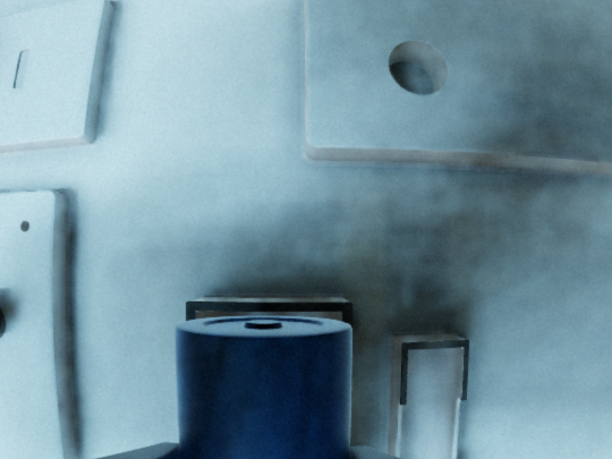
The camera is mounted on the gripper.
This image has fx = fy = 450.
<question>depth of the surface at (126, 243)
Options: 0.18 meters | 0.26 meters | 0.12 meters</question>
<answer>0.12 meters</answer>
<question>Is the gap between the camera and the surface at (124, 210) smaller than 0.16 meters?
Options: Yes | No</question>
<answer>Yes</answer>
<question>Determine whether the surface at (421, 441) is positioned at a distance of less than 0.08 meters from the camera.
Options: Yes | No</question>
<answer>No</answer>
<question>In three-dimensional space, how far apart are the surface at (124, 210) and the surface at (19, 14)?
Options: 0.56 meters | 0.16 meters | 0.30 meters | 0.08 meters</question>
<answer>0.08 meters</answer>
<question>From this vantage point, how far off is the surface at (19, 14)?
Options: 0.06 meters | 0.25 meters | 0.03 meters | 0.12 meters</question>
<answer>0.12 meters</answer>
